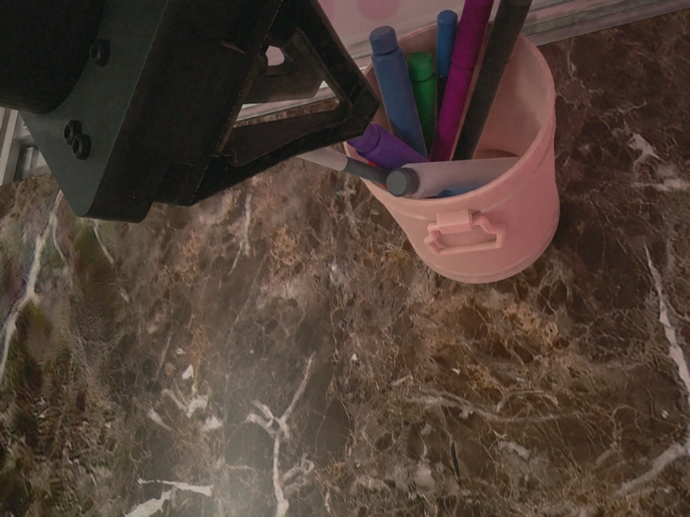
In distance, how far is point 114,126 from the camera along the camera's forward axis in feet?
0.381

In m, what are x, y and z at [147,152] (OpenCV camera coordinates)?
(-0.041, -0.022, 0.122)

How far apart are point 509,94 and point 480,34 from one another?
53 millimetres

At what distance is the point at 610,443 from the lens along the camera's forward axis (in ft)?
0.941

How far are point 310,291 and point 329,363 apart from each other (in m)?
0.049

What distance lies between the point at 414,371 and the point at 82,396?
0.788 ft

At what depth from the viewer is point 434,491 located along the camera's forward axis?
1.010 feet

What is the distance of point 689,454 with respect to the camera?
0.899 feet

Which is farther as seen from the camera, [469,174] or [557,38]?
[557,38]

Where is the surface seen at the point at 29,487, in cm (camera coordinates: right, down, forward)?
(-21.7, 15.7, 40.1)

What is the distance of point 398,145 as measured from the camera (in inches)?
9.74

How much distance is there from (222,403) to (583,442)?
212mm

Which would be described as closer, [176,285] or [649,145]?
[649,145]

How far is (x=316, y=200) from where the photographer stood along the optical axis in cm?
39.6

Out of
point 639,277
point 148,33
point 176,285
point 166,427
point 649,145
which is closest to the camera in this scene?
point 148,33

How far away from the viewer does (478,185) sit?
28.4cm

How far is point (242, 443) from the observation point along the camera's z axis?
13.99 inches
